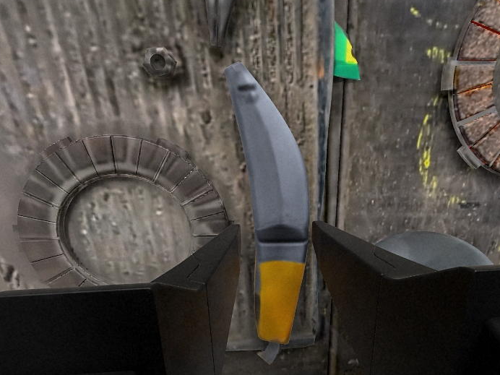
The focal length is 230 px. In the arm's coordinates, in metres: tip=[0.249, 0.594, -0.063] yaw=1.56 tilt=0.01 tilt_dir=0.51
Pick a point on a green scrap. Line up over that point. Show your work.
Green scrap: at (341, 65)
Going straight down, the gripper lands at: (275, 227)
Offset right in the picture ≈ 0.029 m
Offset up in the picture ≈ 0.074 m
Picture right, in the arm's axes = (cos(yaw), sin(yaw)) = (cos(1.56), sin(1.56)) = (0.011, 1.000)
Picture up, in the arm's axes = (-sin(yaw), cos(yaw)) = (-1.000, 0.011)
Move = offset right × picture right + offset up × picture up = 0.029 × (0.011, 1.000) + 0.074 × (-1.000, 0.011) = (-0.074, 0.030) m
New position = tip + move = (0.249, 0.594) + (-0.074, 0.030) = (0.175, 0.624) m
Distance to move = √((-0.074)² + 0.030²) = 0.080 m
Lined up before moving (within 0.02 m)? 0.080 ≥ 0.02, so no
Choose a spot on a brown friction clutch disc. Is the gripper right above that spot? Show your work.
Brown friction clutch disc: at (470, 106)
Going straight down, the gripper lands at: (275, 227)
Offset right in the picture ≈ 0.089 m
Offset up in the picture ≈ 0.057 m
Picture right, in the arm's axes = (cos(yaw), sin(yaw)) = (cos(1.56), sin(1.56)) = (0.011, 1.000)
Picture up, in the arm's axes = (-sin(yaw), cos(yaw)) = (-1.000, 0.011)
Move = offset right × picture right + offset up × picture up = 0.089 × (0.011, 1.000) + 0.057 × (-1.000, 0.011) = (-0.056, 0.090) m
New position = tip + move = (0.249, 0.594) + (-0.056, 0.090) = (0.193, 0.684) m
Distance to move = √((-0.056)² + 0.090²) = 0.106 m
Lined up (within 0.02 m)? 0.106 ≥ 0.02, so no
